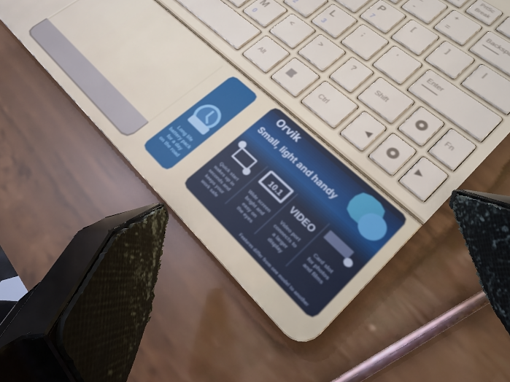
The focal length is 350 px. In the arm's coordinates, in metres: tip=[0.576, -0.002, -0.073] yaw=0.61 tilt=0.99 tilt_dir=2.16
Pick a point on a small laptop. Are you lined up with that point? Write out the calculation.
Small laptop: at (241, 177)
Going straight down, the gripper lands at: (302, 227)
Error right in the image ≈ -0.021 m
Error up in the image ≈ 0.020 m
Image right, in the arm's axes = (cos(yaw), sin(yaw)) = (cos(0.61), sin(0.61)) = (0.820, 0.573)
Image up, in the arm's axes = (-sin(yaw), cos(yaw)) = (-0.573, 0.820)
Move = error right · image right + error up · image up = -0.021 · (0.820, 0.573) + 0.020 · (-0.573, 0.820) = (-0.029, 0.004) m
Target = tip + move = (0.576, -0.002) + (-0.029, 0.004) = (0.547, 0.002) m
Distance to move = √((-0.029)² + 0.004²) = 0.029 m
Lined up (within 0.02 m)? 0.029 ≥ 0.02, so no
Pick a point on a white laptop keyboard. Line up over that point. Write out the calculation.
White laptop keyboard: at (460, 103)
Going straight down, the gripper lands at: (302, 227)
Error right in the image ≈ 0.062 m
Error up in the image ≈ 0.046 m
Image right, in the arm's axes = (cos(yaw), sin(yaw)) = (cos(0.61), sin(0.61)) = (0.820, 0.573)
Image up, in the arm's axes = (-sin(yaw), cos(yaw)) = (-0.573, 0.820)
Move = error right · image right + error up · image up = 0.062 · (0.820, 0.573) + 0.046 · (-0.573, 0.820) = (0.024, 0.073) m
Target = tip + move = (0.576, -0.002) + (0.024, 0.073) = (0.600, 0.071) m
Distance to move = √(0.024² + 0.073²) = 0.077 m
Lined up before moving (within 0.02 m)? 0.077 ≥ 0.02, so no
